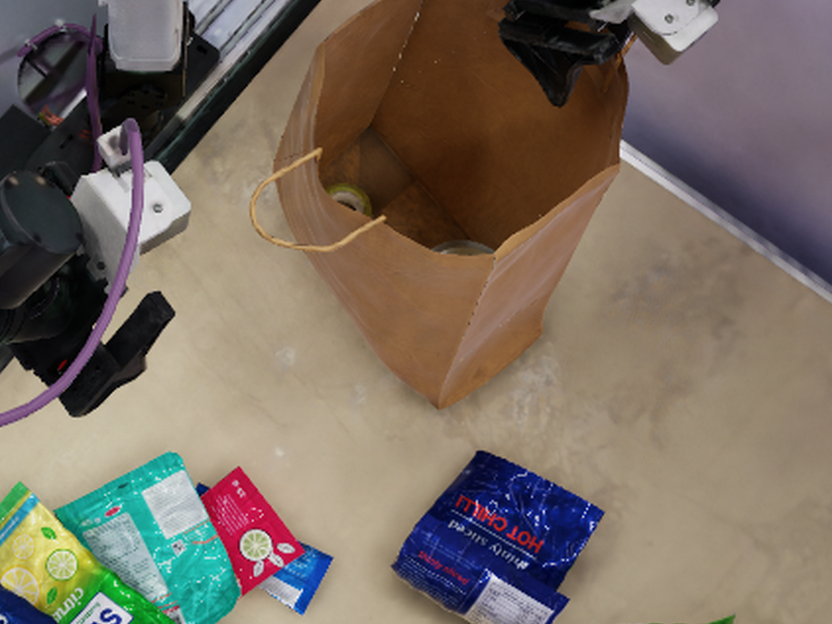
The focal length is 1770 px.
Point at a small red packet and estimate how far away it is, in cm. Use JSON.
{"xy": [258, 524], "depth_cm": 143.1}
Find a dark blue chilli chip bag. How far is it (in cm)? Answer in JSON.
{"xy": [504, 548], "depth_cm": 142.8}
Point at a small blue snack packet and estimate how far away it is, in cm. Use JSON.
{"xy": [303, 583], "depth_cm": 143.7}
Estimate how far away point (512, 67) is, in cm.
139.3
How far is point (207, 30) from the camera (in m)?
1.599
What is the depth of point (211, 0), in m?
1.609
